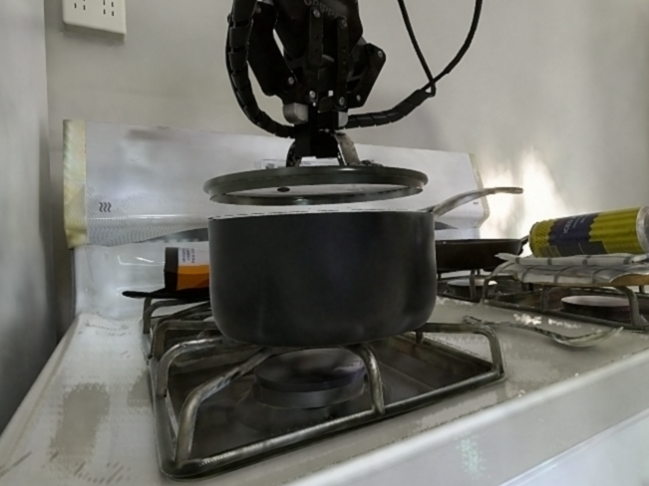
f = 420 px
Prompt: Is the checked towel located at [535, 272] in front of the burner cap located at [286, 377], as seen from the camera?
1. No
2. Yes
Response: 1

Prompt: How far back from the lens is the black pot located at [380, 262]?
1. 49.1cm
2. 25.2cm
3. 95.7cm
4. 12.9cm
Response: 2

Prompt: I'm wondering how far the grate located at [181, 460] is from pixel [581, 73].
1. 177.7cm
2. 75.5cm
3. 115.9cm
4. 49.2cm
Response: 1

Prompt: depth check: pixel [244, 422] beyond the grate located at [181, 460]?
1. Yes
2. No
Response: 1

